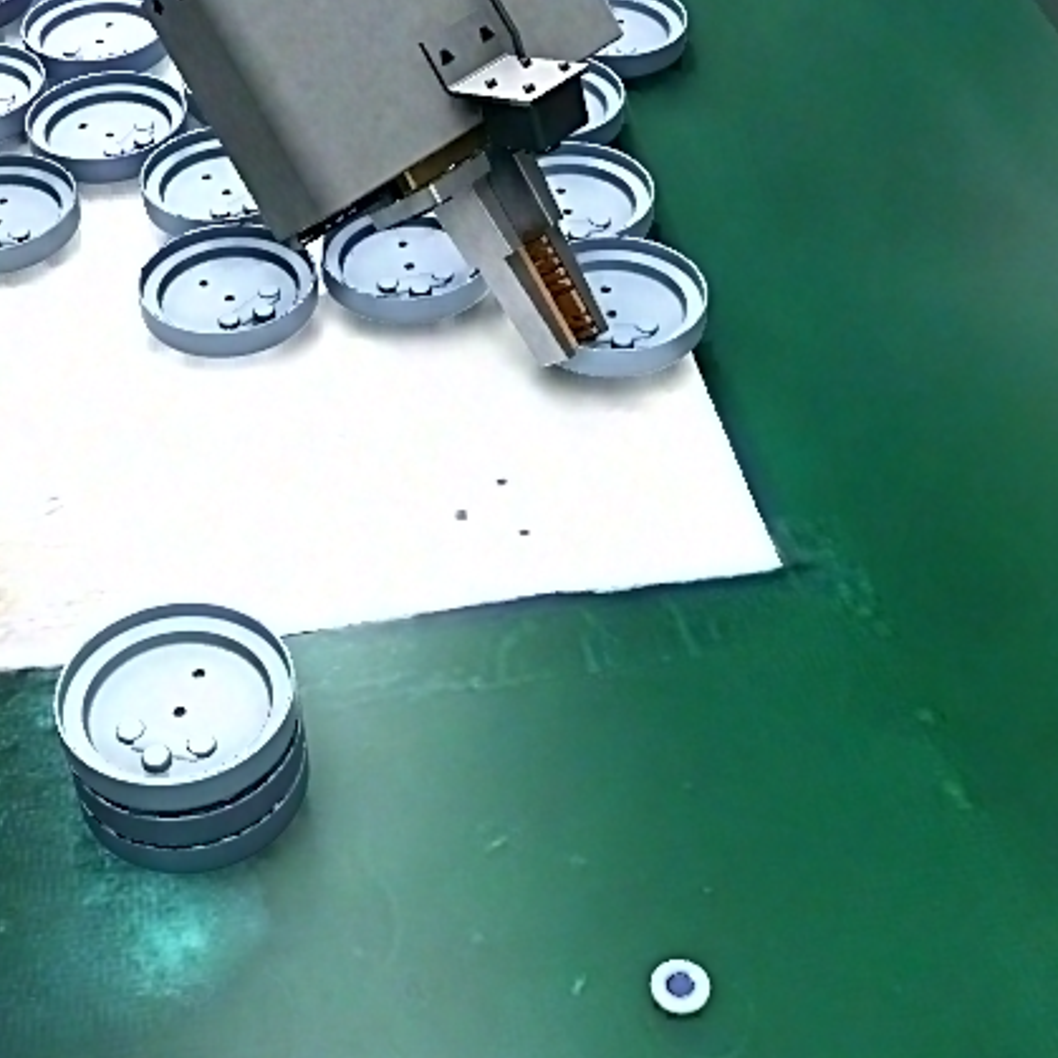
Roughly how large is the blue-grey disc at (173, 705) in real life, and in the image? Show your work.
Actual size ~ 6.6 cm
Edges: (53, 705), (297, 705)
Apparent size = 297 - 53 = 244 px
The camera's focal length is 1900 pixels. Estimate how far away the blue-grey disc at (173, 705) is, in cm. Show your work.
Distance from the camera = focal length * actual size / apparent size = 1900 * 6.6 / 244 = 51.4 cm
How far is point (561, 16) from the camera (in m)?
0.613
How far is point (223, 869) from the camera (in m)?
0.510
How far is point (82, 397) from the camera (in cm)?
65.3
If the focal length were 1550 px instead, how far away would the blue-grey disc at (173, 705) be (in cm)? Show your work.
Distance from the camera = focal length * actual size / apparent size = 1550 * 6.6 / 244 = 41.9 cm
